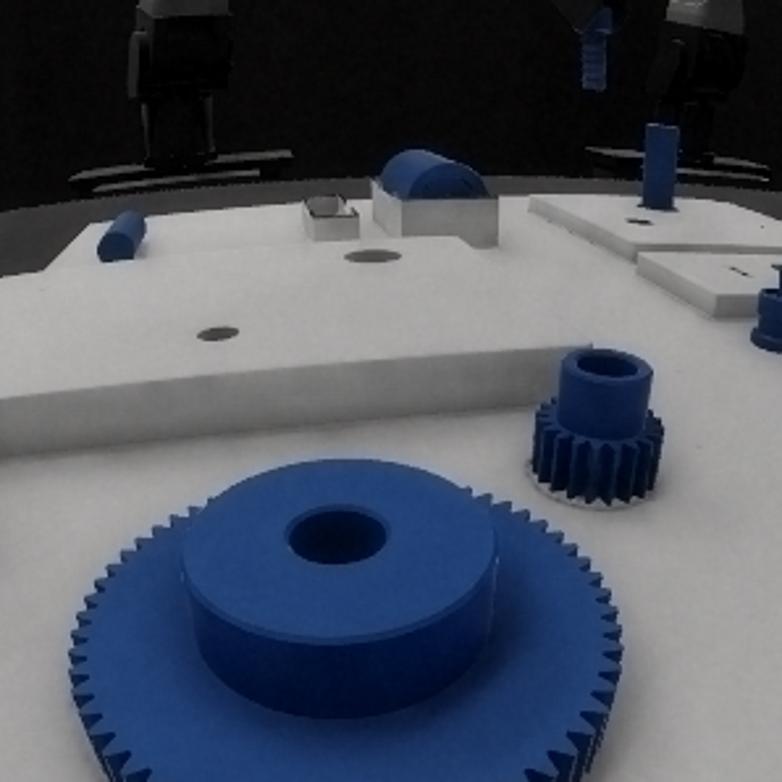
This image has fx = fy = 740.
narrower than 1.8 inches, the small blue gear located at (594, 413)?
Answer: yes
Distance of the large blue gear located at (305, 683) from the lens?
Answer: around 2.6 inches
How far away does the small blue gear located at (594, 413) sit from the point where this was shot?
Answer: around 4.5 inches
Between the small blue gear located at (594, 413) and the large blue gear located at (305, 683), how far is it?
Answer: around 2.7 inches
